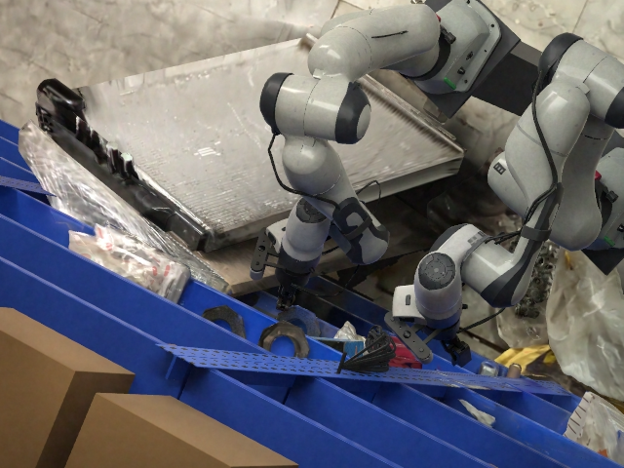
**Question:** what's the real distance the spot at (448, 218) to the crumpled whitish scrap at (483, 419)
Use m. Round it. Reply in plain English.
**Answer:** As the crow flies, the spot at (448, 218) to the crumpled whitish scrap at (483, 419) is 1.0 meters.

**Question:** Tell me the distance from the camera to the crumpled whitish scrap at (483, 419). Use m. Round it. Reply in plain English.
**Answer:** From the lens, the crumpled whitish scrap at (483, 419) is about 4.4 meters away.

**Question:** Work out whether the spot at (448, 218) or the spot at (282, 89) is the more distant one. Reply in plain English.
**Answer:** Seen from the camera, of the spot at (448, 218) and the spot at (282, 89) the further one is the spot at (448, 218).

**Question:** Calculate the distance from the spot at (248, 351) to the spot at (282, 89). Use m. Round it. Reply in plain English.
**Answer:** The direct distance between the spot at (248, 351) and the spot at (282, 89) works out to 0.5 meters.

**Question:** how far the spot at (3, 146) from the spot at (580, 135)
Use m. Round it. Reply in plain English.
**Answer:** Straight-line distance, the spot at (3, 146) to the spot at (580, 135): 2.0 meters.

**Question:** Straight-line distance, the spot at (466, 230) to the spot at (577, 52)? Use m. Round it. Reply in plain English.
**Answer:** A string stretched from the spot at (466, 230) to the spot at (577, 52) would measure 0.4 meters.

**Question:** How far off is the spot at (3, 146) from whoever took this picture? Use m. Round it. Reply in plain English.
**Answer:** Along the camera's viewing axis, the spot at (3, 146) is 5.4 meters out.

